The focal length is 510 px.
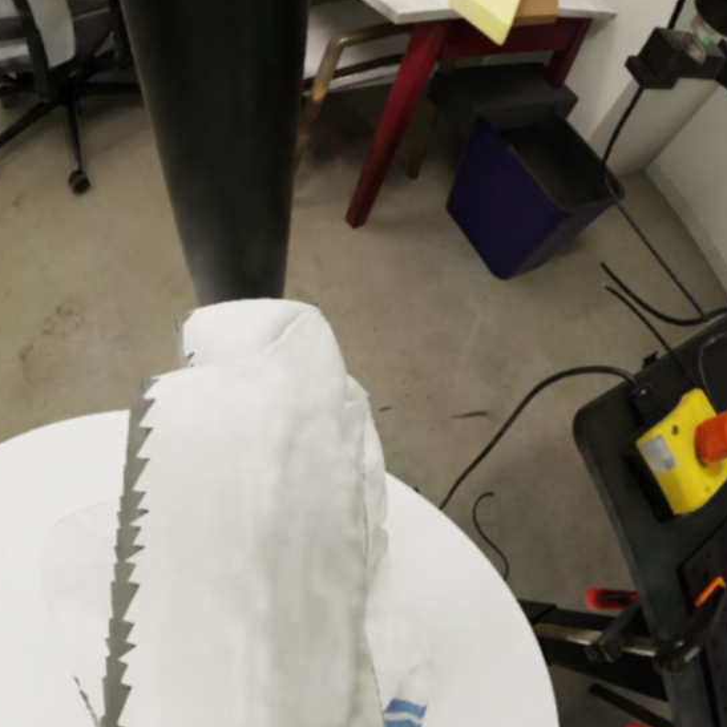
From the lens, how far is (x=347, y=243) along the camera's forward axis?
1.41 meters

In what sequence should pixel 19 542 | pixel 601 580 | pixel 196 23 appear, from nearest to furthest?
pixel 196 23 → pixel 19 542 → pixel 601 580

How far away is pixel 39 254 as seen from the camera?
1240 millimetres

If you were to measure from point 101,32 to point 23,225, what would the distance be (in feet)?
2.07

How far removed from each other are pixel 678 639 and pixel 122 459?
0.52m

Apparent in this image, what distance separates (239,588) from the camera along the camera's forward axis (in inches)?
2.60

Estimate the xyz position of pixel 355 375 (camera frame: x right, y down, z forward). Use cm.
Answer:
(-2.0, 3.0, 127.7)

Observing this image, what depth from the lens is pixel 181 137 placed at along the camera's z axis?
80mm

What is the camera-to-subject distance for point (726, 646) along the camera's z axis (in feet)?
1.11

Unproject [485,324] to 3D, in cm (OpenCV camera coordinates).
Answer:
(34.4, -11.7, 141.0)

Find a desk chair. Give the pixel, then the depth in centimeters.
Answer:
(37, 39), 92.3 centimeters

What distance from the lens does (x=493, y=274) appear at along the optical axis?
147.4 centimetres

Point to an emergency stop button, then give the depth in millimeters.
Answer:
(673,433), 345 millimeters

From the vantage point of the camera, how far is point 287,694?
0.06 meters

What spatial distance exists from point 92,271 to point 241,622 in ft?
4.65

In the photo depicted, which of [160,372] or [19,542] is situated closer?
[19,542]

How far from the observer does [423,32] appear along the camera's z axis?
0.89 m

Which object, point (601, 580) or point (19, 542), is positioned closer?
point (19, 542)

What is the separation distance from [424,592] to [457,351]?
0.97m
